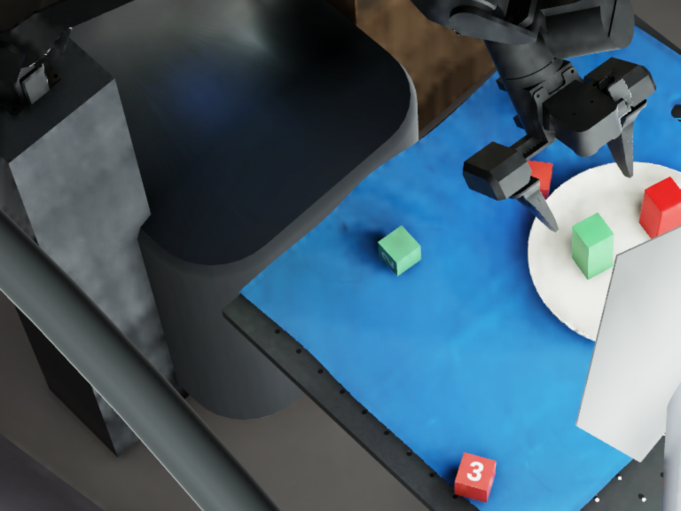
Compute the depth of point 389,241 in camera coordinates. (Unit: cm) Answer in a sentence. The depth is 193 cm.
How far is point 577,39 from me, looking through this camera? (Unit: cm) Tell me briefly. Depth: 175 cm.
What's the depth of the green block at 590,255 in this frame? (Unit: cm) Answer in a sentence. The depth is 189 cm.
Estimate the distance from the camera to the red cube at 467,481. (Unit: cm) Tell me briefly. About 181 cm from the camera.
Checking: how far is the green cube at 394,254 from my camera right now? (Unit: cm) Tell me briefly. About 192 cm.
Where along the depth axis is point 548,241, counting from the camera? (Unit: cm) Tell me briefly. Estimated at 195 cm.
